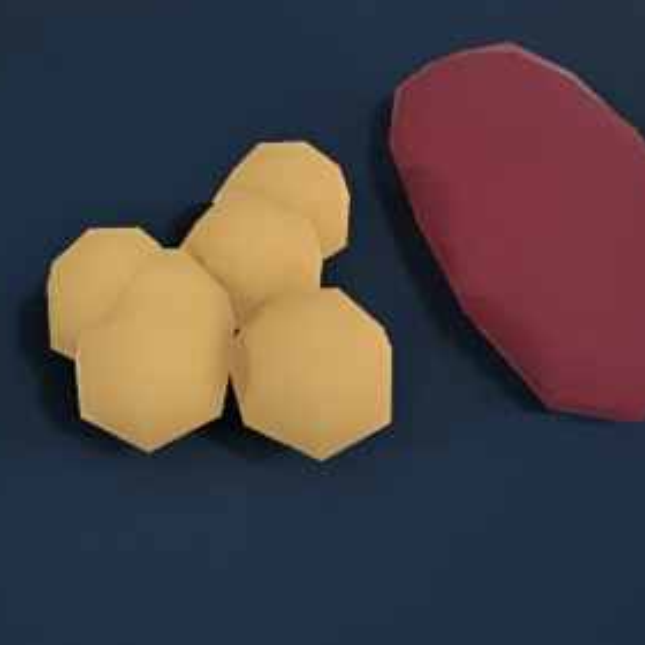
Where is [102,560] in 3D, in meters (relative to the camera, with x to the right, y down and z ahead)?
(-0.034, 0.034, 0.075)

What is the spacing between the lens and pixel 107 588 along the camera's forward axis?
0.242 feet

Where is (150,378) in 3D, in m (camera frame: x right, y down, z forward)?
(-0.023, 0.007, 0.064)

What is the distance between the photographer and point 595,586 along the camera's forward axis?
8.9 centimetres

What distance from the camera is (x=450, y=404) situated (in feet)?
0.314

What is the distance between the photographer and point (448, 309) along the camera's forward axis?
10.4cm

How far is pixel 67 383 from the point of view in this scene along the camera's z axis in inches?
3.29

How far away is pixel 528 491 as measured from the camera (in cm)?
9.2

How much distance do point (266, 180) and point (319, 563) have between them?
0.188 feet

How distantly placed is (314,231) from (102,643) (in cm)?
6.6

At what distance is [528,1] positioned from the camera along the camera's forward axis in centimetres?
15.5

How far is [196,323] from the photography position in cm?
6.8

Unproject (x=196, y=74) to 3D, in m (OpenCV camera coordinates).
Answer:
(-0.034, -0.068, 0.122)

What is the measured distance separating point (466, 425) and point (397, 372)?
13 millimetres

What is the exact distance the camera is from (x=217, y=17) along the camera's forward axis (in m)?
0.135
